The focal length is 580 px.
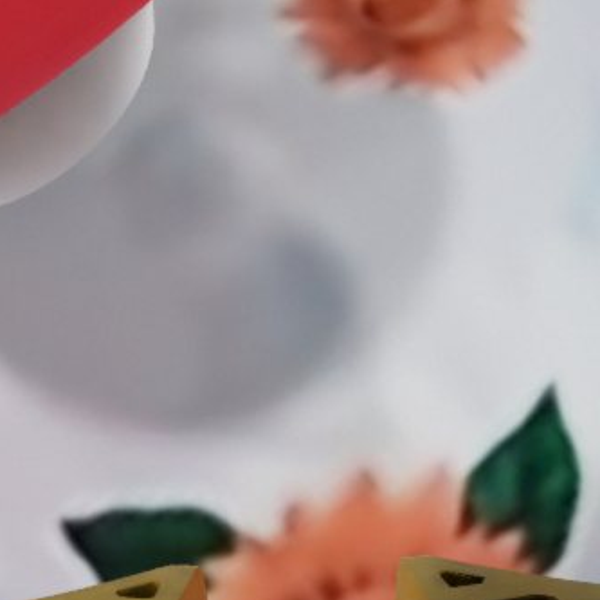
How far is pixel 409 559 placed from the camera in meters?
0.08

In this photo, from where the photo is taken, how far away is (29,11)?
5.5cm

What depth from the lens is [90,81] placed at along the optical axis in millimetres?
98

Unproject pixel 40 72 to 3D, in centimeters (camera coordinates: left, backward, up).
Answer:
(2.8, -5.4, 2.4)

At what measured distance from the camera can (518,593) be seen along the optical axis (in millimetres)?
64

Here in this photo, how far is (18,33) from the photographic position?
0.179 ft

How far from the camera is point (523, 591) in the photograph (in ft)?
0.21

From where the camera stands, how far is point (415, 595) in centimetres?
7.4

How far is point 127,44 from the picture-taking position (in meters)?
0.10

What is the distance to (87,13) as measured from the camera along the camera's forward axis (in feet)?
0.18
